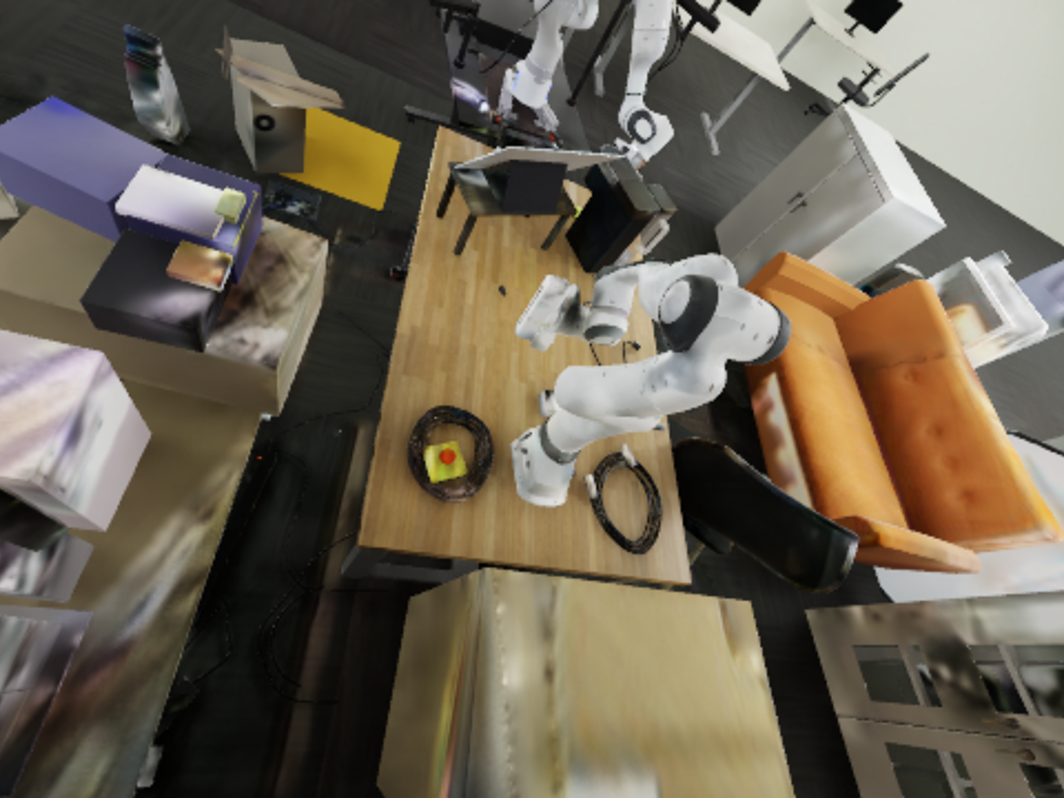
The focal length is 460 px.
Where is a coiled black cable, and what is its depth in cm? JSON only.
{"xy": [619, 541], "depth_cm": 124.9}
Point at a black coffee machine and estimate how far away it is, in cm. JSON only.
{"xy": [610, 224], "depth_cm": 156.8}
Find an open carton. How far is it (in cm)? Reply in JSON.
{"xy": [273, 96], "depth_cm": 190.6}
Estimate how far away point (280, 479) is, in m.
1.684
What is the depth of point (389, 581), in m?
1.678
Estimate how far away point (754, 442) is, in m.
2.828
